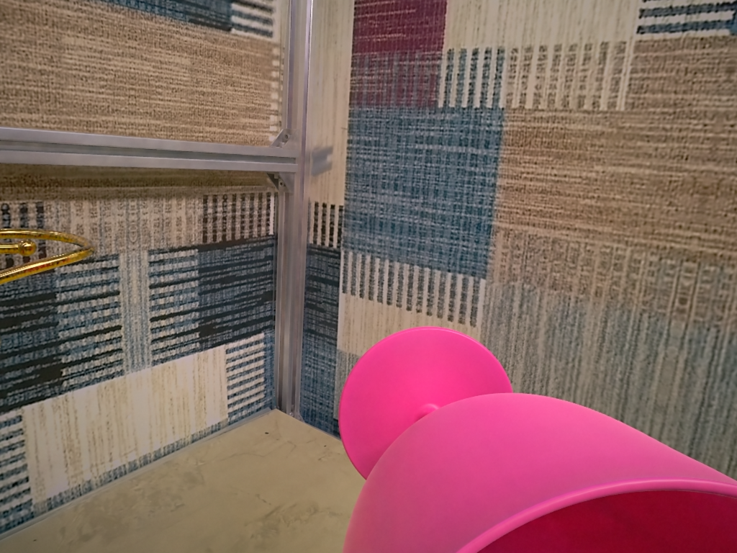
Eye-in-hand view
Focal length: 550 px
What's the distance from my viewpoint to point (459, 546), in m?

about 0.068 meters

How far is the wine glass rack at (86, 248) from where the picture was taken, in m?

about 0.197 meters

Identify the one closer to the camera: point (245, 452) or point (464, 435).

point (464, 435)

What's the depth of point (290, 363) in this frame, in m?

about 0.814 meters

